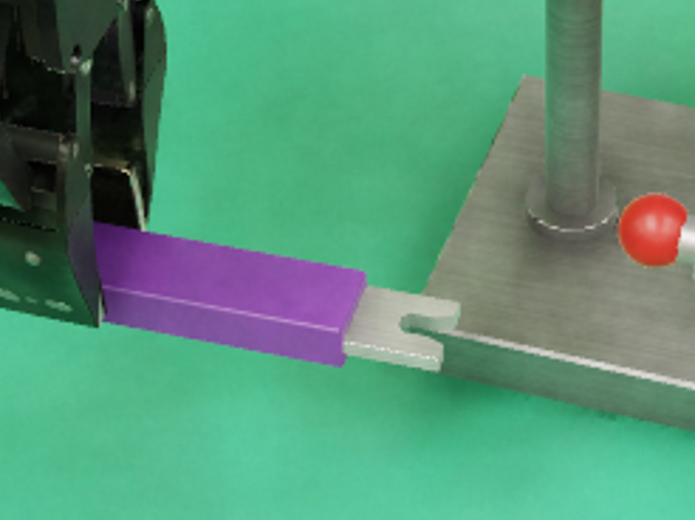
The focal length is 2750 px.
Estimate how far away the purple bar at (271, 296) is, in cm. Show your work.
Real size ≈ 2.2 cm
Edge pixels: (261, 352), (279, 254)
Size in the image = √((279 − 261)² + (352 − 254)²) = 100 px
Distance = focal length × real size ÷ size in the image = 2750 × 2.2 ÷ 100 = 60.5 cm
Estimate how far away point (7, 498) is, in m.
0.667
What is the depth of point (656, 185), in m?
0.717
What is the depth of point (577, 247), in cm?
70.0
